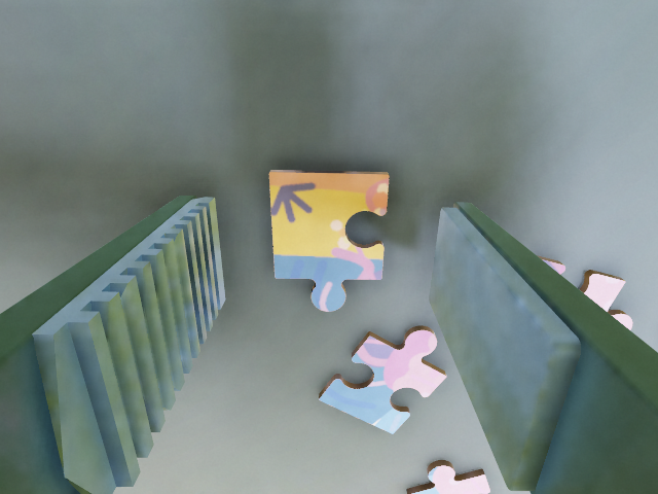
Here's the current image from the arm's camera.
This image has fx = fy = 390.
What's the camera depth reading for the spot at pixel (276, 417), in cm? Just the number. 13.4
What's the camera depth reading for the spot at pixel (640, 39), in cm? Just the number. 8.6
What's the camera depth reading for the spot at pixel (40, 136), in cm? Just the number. 9.8
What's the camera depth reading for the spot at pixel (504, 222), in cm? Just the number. 10.4
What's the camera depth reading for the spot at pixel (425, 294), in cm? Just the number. 11.4
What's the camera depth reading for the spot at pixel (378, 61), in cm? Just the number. 8.9
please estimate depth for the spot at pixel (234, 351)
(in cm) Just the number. 12.3
